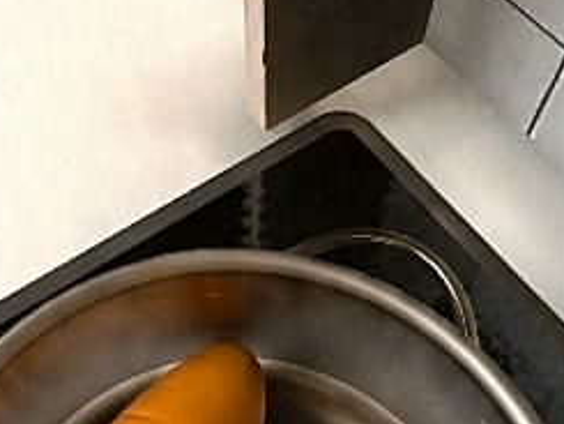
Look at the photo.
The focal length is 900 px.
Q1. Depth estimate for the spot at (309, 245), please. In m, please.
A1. 0.193 meters

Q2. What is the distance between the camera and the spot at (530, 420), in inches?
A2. 6.5 inches

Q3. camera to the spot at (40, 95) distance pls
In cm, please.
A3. 27.1 centimeters

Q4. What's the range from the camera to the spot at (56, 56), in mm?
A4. 279 millimeters

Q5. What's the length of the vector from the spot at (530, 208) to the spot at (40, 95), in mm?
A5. 147 millimeters

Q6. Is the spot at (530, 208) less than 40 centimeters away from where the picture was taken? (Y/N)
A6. Y

